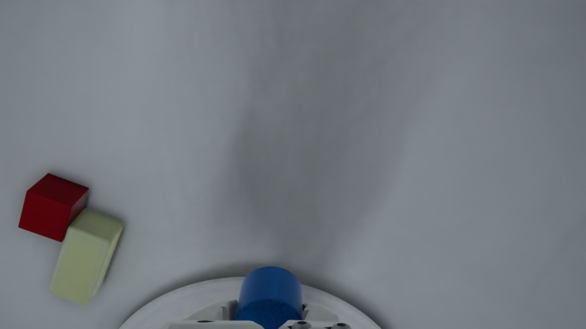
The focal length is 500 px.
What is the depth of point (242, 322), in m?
0.13
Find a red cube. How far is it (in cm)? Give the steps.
Position in the image: (60, 201)
Endpoints: (42, 235), (62, 178)
Apparent size = √((62 − 42)² + (235 − 178)²) = 60 px
Real size ≈ 2.8 cm
Distance = focal length × real size ÷ apparent size = 500 × 2.8 ÷ 60 = 23.3 cm
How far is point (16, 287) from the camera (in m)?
0.26
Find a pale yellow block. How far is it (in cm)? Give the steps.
Position in the image: (70, 275)
Endpoints: (68, 300), (100, 212)
Apparent size = √((100 − 68)² + (300 − 212)²) = 94 px
Real size ≈ 4.4 cm
Distance = focal length × real size ÷ apparent size = 500 × 4.4 ÷ 94 = 23.4 cm
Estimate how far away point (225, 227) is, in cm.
24.4
